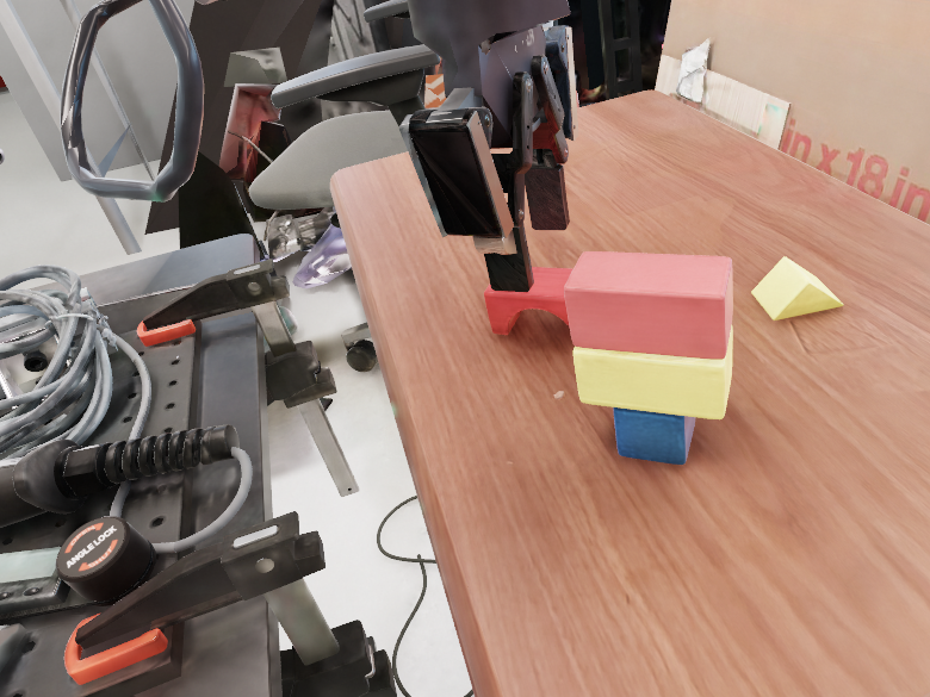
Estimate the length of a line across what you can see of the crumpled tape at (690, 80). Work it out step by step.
Real size ~ 5.0 cm
Opposite edges: (687, 99), (696, 47)
Size in the image = sqrt((696 - 687)**2 + (99 - 47)**2) = 53 px
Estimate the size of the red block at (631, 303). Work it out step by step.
Real size ~ 6.3 cm
Opposite edges: (565, 301), (733, 308)
Size in the image = sqrt((733 - 565)**2 + (308 - 301)**2) = 168 px
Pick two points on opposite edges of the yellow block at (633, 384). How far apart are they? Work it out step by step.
Real size ~ 6.3 cm
Opposite edges: (578, 392), (732, 371)
Size in the image = sqrt((732 - 578)**2 + (392 - 371)**2) = 155 px
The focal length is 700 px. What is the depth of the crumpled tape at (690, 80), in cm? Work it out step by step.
Depth = focal length * real size / size in the image = 700 * 5.0 / 53 = 66.0 cm
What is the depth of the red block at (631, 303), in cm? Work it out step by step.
Depth = focal length * real size / size in the image = 700 * 6.3 / 168 = 26.2 cm
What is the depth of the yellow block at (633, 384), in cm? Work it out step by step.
Depth = focal length * real size / size in the image = 700 * 6.3 / 155 = 28.5 cm
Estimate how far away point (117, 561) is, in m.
0.32
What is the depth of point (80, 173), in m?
0.20
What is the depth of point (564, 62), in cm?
36.7
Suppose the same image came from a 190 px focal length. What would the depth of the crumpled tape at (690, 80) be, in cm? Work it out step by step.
Depth = focal length * real size / size in the image = 190 * 5.0 / 53 = 17.9 cm
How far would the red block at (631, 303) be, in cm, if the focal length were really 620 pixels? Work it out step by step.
Depth = focal length * real size / size in the image = 620 * 6.3 / 168 = 23.2 cm
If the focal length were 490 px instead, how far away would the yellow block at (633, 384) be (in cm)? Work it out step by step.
Depth = focal length * real size / size in the image = 490 * 6.3 / 155 = 19.9 cm
